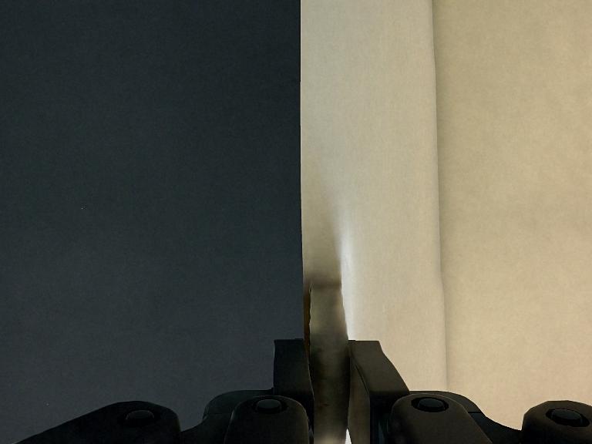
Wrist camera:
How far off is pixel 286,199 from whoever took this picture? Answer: Somewhere near 26.1 cm.
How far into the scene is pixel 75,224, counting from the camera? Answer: 26.3 cm.
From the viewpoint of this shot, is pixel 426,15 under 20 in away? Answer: yes
